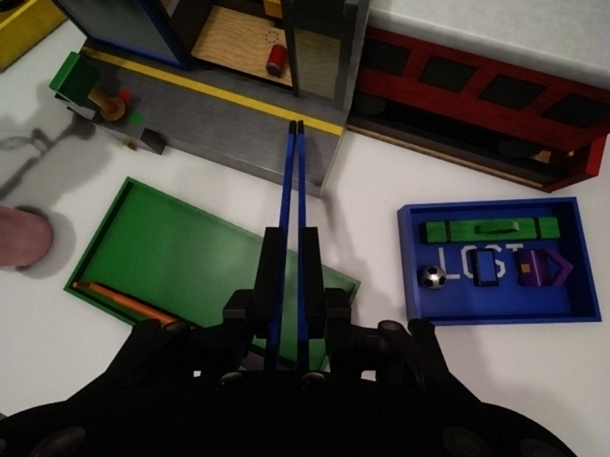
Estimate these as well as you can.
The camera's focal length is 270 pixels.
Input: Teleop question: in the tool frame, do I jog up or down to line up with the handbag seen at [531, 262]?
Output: down
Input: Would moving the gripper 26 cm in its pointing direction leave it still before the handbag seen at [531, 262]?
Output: no
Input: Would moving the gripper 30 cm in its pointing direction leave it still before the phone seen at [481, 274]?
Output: no
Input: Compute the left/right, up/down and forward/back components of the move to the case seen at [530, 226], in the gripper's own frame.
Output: right: 20.2 cm, up: 1.3 cm and forward: 13.3 cm
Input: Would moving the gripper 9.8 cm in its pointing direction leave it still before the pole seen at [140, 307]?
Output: yes
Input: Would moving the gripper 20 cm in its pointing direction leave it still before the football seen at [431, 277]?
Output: no
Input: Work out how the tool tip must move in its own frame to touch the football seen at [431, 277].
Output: right: 11.4 cm, down: 2.8 cm and forward: 12.1 cm
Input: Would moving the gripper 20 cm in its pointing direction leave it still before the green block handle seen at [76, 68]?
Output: no
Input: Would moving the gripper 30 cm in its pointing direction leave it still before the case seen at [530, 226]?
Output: no
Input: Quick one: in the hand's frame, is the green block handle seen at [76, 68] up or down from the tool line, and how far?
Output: up: 13.8 cm
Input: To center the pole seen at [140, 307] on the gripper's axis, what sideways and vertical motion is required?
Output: left: 14.3 cm and down: 6.1 cm
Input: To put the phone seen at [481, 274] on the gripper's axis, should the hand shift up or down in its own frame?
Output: down
